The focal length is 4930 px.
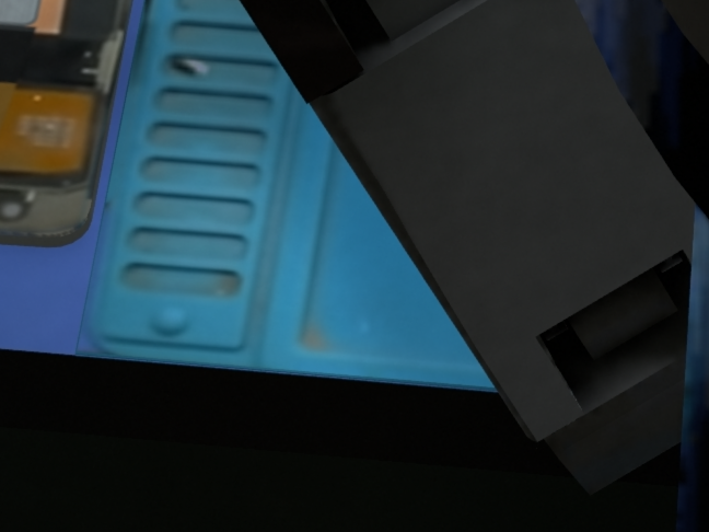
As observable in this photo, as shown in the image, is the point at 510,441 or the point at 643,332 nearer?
the point at 643,332

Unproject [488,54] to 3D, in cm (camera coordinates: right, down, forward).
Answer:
(1.6, -2.5, 58.1)

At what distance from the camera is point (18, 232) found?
2.471 feet

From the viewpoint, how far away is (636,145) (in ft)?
1.969

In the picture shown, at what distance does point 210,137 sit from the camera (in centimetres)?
76.8

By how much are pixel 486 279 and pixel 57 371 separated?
0.502 ft

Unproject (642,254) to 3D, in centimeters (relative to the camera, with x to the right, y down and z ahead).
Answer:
(3.6, -0.1, 61.3)

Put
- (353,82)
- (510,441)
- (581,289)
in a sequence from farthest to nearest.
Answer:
(510,441)
(581,289)
(353,82)

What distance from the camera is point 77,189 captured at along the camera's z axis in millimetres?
758

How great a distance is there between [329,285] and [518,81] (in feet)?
0.547

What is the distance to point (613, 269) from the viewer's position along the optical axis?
0.613 metres

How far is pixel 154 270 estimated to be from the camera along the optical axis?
75.1 centimetres

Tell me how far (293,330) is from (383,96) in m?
0.167

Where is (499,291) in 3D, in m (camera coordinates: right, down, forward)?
(0.018, 0.003, 0.609)

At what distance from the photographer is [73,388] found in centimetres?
74.9

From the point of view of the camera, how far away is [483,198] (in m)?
0.597

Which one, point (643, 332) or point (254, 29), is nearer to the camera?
point (643, 332)

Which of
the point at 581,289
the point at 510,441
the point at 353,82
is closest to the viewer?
the point at 353,82

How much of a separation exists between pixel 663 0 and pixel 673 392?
34.0cm

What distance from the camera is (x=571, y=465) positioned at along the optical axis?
25.70 inches

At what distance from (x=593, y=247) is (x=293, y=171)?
0.159 meters

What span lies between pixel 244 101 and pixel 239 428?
54 mm

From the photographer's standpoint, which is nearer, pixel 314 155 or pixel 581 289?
pixel 581 289
